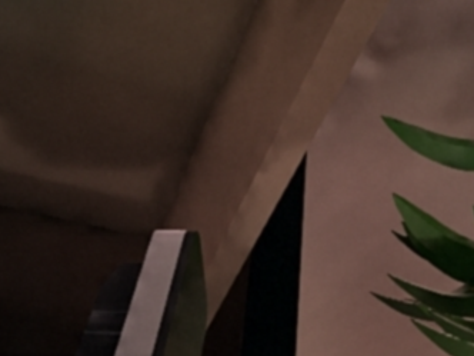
In this image, is the spot at (34, 188) less than 6 inches from the tips of the fingers? Answer yes or no.
no
